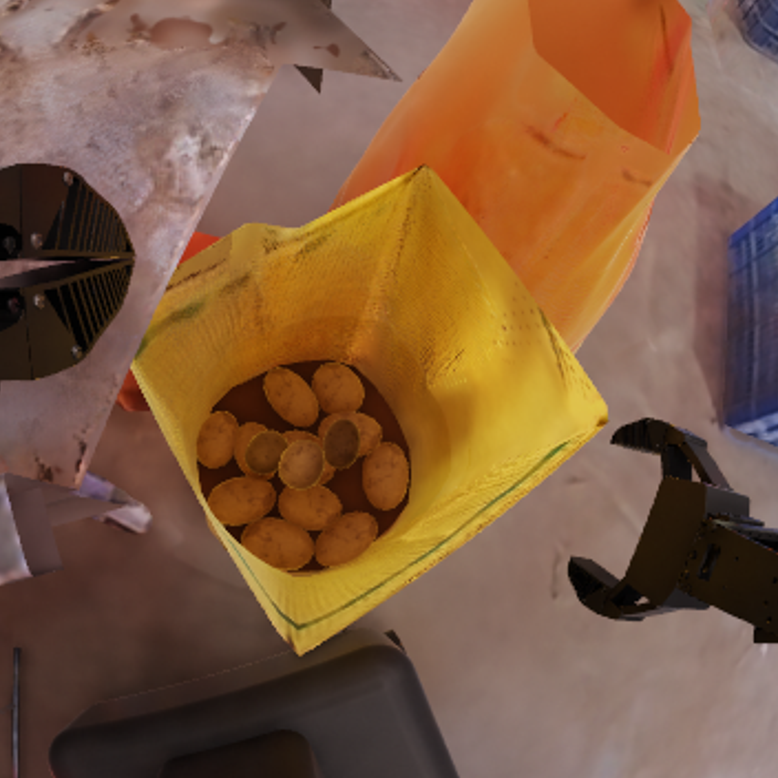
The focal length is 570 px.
How wide must the gripper open to fit around the potato at 308,467? Tell me briefly. Answer: About 41 millimeters across.
